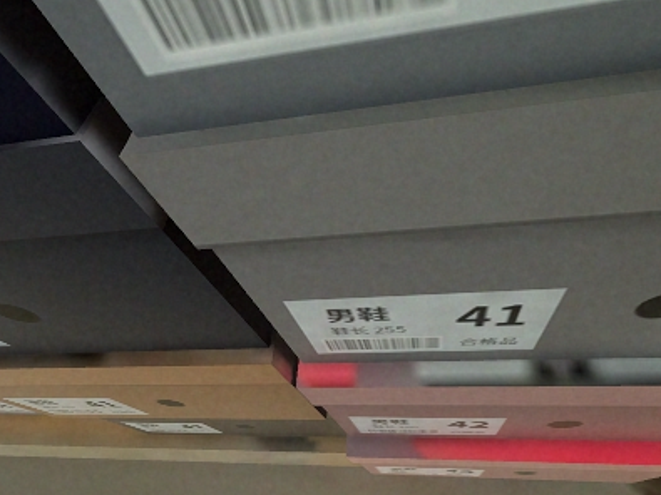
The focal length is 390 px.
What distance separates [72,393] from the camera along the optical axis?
249 millimetres

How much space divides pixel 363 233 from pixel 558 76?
0.153ft

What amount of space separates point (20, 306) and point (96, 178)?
0.341 feet

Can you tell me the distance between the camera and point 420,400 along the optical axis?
0.168m

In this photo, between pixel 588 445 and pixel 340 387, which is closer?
pixel 340 387

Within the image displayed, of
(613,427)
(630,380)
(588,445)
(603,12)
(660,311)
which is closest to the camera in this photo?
(603,12)

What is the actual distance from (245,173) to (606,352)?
14.5cm

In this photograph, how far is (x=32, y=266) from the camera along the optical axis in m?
0.133

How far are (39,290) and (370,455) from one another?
0.206 m

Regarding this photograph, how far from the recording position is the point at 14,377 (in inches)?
8.56

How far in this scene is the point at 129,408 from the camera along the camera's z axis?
275 millimetres

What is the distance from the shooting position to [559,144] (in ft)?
0.216

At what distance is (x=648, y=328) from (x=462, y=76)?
0.115 metres

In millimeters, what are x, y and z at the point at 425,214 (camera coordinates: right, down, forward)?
(21, -7, 83)

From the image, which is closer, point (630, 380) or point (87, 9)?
point (87, 9)

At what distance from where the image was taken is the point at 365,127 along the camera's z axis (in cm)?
6.7

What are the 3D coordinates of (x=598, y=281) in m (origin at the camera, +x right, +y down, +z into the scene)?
(0.073, 0.010, 0.101)

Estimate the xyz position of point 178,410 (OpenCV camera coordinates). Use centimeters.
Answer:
(-10.5, 11.5, 27.0)

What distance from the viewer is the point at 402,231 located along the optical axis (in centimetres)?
8.8

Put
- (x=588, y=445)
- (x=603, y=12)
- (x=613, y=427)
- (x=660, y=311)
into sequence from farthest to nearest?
(x=588, y=445) > (x=613, y=427) > (x=660, y=311) > (x=603, y=12)

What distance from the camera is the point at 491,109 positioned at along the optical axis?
0.204 ft

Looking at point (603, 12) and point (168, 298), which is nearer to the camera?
point (603, 12)

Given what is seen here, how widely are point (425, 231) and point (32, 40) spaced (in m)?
0.086
